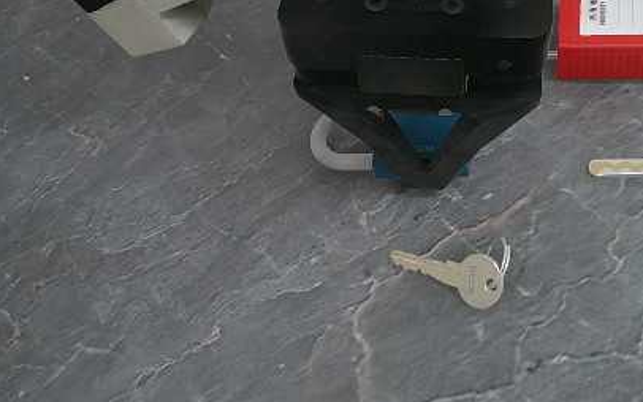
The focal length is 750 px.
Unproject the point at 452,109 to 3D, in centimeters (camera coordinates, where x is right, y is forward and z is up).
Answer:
(3.7, 20.8, 2.5)

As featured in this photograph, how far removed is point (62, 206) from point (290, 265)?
109mm

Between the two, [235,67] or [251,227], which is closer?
[251,227]

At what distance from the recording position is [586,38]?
27.8cm

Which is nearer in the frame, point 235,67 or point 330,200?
point 330,200

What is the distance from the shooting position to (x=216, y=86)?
1.122ft

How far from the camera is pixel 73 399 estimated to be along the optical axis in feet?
0.893

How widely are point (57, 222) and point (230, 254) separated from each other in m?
0.081

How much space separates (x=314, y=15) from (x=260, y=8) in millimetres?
192

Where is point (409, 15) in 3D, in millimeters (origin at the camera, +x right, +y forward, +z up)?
(21, 176, 43)

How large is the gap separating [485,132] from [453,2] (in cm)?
5.6

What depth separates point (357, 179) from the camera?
29.4cm

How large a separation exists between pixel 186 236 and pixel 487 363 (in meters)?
0.129

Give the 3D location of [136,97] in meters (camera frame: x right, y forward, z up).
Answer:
(-0.084, 0.351, 0.047)

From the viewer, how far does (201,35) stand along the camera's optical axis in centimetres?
36.3

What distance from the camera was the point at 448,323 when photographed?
0.825 ft

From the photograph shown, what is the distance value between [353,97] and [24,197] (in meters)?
0.186

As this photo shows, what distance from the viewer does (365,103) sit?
21.2 cm

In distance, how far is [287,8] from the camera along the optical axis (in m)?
0.182

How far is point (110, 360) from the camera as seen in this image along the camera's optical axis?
10.92 inches
